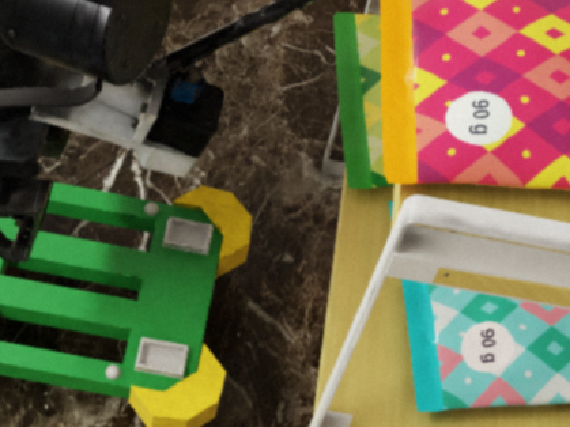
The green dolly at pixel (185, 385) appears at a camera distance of 78.5 cm.
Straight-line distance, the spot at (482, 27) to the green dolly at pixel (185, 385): 31.3 cm.
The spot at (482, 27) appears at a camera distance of 57.1 cm.
